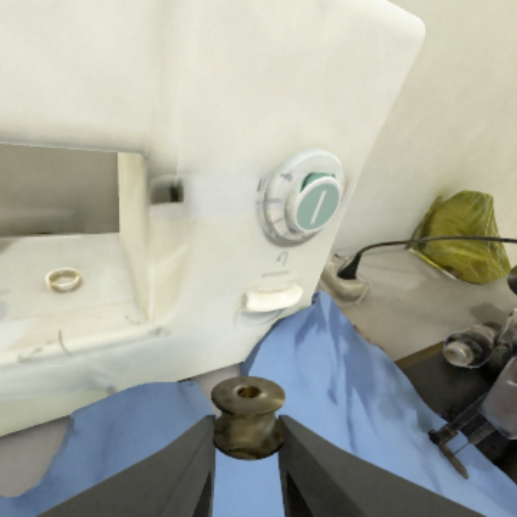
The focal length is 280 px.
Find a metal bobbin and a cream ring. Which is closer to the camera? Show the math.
Metal bobbin: pixel (259, 404), depth ≈ 7.2 cm
Cream ring: pixel (53, 275), depth ≈ 22.7 cm
Comparison: 7.2 < 22.7
Answer: metal bobbin
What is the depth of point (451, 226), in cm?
56.1
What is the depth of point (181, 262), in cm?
18.0
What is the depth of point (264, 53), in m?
0.133
